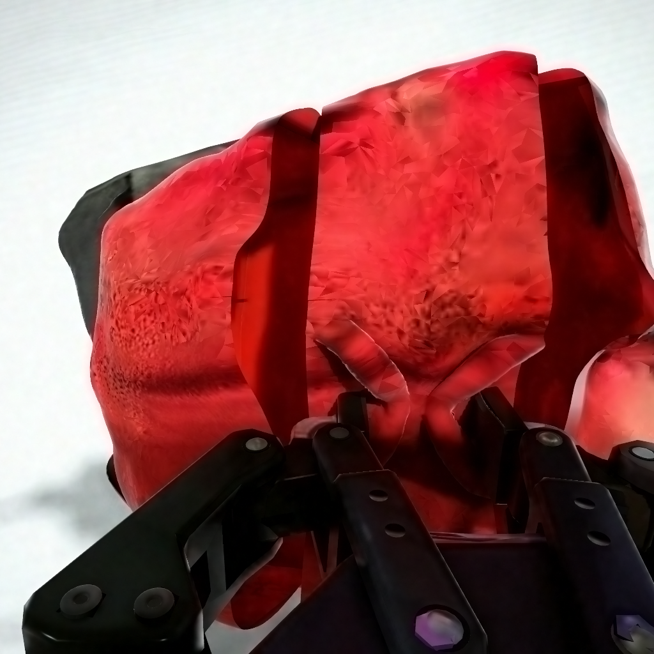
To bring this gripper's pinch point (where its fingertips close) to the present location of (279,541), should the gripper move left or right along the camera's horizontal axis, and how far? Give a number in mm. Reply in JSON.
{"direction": "left", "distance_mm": 38}

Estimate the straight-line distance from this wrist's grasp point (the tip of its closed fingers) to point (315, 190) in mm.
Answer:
109

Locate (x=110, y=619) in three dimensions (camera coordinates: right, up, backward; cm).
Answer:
(-2.9, -3.9, -6.9)

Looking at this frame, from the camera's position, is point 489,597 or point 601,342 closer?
point 489,597

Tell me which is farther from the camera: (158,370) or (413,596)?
(158,370)

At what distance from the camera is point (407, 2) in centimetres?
54.4

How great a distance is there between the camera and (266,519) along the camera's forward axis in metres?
0.112

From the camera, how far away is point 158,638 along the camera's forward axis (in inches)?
2.67

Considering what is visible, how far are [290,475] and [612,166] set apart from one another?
0.153 meters

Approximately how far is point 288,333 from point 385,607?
0.182m

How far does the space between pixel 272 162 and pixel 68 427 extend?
0.251m

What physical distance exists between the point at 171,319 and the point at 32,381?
0.853 feet

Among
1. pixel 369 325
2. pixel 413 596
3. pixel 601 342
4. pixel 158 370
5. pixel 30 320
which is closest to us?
pixel 413 596

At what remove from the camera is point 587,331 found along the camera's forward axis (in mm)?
223

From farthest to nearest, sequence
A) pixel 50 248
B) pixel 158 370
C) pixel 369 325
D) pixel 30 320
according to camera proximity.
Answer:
1. pixel 50 248
2. pixel 30 320
3. pixel 158 370
4. pixel 369 325

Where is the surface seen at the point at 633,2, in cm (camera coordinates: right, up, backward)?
(30.7, 32.6, -52.3)

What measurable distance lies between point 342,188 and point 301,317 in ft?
0.342

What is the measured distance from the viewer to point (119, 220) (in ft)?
0.600

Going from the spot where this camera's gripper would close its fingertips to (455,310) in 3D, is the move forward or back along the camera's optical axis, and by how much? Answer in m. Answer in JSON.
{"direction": "back", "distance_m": 0.029}

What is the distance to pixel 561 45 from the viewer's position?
0.497 m

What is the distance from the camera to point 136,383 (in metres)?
0.169

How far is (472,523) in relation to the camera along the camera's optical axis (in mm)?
164

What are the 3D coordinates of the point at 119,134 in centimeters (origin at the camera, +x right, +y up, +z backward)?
(-19.0, 17.6, -47.8)

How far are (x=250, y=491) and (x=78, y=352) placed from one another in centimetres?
30.9

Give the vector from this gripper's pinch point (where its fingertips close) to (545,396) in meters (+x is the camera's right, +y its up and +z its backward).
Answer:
(0.070, -0.009, -0.065)

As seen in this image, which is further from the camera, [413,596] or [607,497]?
[607,497]

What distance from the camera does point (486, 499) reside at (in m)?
0.166
